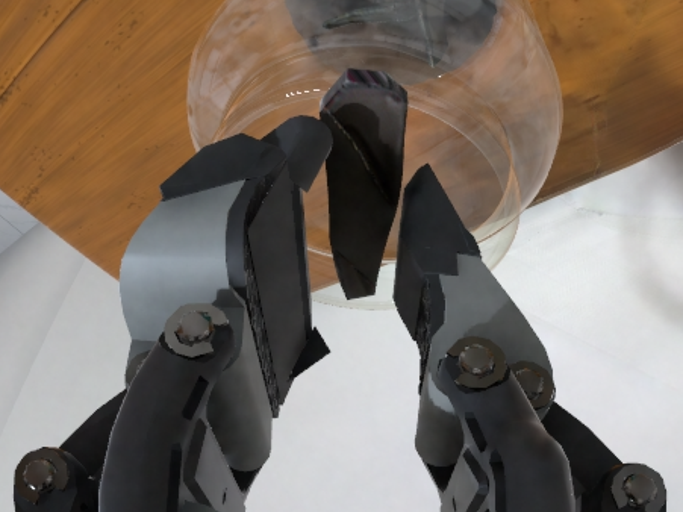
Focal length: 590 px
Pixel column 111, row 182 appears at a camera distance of 449 mm.
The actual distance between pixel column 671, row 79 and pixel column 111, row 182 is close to 415 mm.
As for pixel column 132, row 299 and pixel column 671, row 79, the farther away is pixel column 671, row 79.
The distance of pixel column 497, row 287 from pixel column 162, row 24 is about 304 mm.
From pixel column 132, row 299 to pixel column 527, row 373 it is 62 mm.
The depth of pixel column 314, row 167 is 99 mm.
